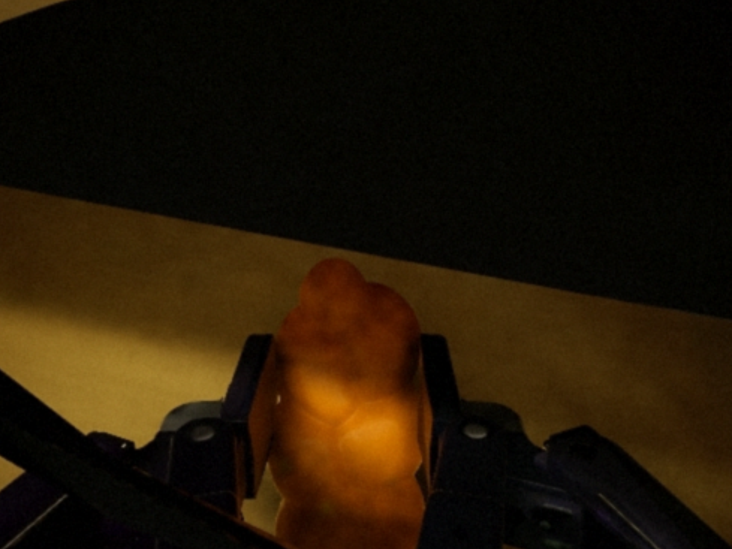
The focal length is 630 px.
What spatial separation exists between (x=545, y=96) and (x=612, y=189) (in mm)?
35

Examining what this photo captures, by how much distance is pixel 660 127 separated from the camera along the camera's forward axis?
15.0cm

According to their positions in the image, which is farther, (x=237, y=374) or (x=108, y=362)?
(x=108, y=362)

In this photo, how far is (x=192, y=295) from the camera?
0.218 metres

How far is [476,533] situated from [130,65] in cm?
15.8

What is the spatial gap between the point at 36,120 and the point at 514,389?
180mm

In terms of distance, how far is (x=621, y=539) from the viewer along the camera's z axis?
0.099 m

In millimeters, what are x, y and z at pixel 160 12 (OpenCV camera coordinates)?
(-53, -68, 165)

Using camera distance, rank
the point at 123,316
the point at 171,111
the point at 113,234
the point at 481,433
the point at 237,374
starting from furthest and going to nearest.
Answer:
the point at 113,234, the point at 123,316, the point at 171,111, the point at 237,374, the point at 481,433

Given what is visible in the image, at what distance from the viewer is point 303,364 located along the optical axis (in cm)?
15.4

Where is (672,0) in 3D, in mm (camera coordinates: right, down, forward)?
(61, -55, 126)

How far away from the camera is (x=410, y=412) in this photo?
154 mm

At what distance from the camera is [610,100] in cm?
14.8

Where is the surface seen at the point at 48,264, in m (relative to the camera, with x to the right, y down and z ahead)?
(-0.115, -0.004, 0.230)

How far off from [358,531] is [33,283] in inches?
5.93

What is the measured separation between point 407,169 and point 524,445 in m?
0.091

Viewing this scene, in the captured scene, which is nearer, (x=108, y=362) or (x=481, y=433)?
(x=481, y=433)

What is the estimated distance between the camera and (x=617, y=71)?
0.142 m

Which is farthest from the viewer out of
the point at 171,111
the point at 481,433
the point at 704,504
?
the point at 171,111

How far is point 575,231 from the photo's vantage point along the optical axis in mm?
186

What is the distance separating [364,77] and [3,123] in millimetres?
140

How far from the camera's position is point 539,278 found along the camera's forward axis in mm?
208

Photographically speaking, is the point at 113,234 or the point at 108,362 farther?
the point at 113,234
